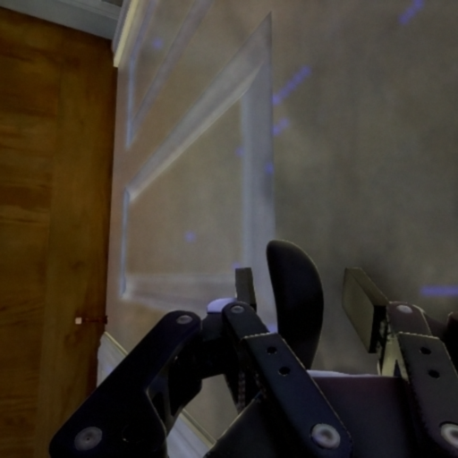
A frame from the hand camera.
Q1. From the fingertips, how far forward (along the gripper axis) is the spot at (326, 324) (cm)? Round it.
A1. Close to 2 cm.

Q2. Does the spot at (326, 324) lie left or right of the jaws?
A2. Easy: right.

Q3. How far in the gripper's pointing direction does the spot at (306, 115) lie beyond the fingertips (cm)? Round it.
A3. Around 8 cm forward.

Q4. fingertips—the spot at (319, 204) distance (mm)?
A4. roughly 61 mm

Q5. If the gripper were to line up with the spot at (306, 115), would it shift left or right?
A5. Easy: right.

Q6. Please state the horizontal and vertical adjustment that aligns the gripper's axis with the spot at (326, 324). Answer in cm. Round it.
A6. It's 2 cm right and 3 cm down.

